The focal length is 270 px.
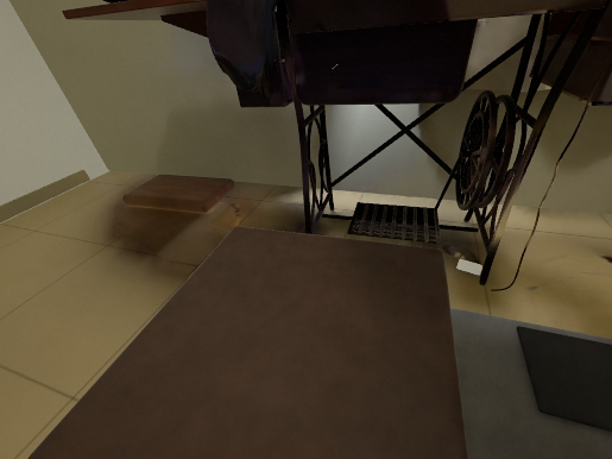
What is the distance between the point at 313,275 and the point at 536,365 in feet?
1.355

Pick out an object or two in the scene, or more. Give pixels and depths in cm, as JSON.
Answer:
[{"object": "dark blue garment", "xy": [244, 30], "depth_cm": 58.0}]

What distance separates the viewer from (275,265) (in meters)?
0.352

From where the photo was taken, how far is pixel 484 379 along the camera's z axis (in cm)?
40.7

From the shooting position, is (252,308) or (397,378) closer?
(397,378)

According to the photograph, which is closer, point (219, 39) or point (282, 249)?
point (282, 249)

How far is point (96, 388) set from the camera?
246 mm

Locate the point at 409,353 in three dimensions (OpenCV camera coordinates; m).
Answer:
(0.096, 0.115, 0.235)

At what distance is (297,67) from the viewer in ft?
2.087

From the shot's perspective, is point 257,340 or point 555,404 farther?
point 555,404

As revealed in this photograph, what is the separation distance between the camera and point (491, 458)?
1.079 feet

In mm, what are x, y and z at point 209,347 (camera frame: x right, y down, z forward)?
(-93, 118, 265)

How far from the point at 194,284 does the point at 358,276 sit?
20.3cm

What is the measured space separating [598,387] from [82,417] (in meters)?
0.652

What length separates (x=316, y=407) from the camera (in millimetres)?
209

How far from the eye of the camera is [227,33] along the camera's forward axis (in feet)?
1.931

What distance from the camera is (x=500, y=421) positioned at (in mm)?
360

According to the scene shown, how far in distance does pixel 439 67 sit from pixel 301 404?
2.105 ft
